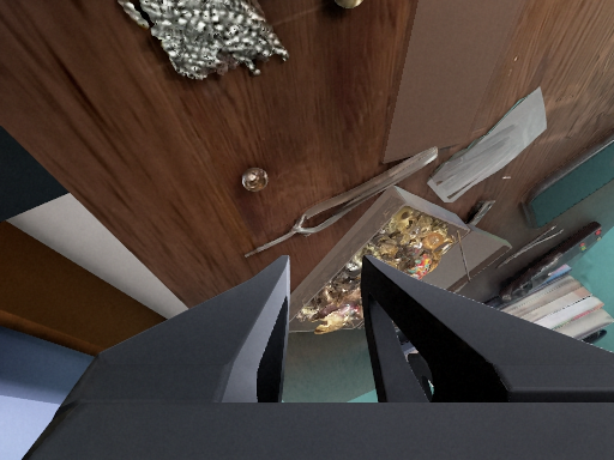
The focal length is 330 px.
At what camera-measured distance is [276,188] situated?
16.6cm

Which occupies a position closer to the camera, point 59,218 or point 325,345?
point 325,345

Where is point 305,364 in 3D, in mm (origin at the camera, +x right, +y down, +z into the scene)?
(-2, 164, 400)

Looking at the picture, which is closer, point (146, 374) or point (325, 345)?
point (146, 374)

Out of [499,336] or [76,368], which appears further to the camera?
[76,368]

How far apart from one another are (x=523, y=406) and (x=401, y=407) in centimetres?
1.3

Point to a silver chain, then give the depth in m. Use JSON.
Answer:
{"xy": [214, 47], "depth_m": 0.103}

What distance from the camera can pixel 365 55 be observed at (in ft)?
0.426

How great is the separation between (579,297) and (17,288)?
1228 mm

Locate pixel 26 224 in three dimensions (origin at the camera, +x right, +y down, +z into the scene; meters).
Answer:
(-0.828, -0.016, 0.974)

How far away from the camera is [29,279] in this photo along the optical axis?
3.047 ft

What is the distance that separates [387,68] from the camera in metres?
0.138

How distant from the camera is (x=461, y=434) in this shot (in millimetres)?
34

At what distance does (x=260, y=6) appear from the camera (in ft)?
0.344

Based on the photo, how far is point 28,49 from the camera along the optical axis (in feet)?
0.303

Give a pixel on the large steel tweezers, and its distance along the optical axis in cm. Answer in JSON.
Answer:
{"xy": [387, 176], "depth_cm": 18.3}

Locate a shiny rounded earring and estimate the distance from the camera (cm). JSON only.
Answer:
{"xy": [251, 182], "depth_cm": 14.6}

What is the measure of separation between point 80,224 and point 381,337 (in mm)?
1197

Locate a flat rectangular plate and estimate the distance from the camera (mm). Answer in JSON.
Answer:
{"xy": [426, 106], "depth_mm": 157}

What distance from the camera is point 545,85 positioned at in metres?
0.181

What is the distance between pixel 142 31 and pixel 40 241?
4.021 ft
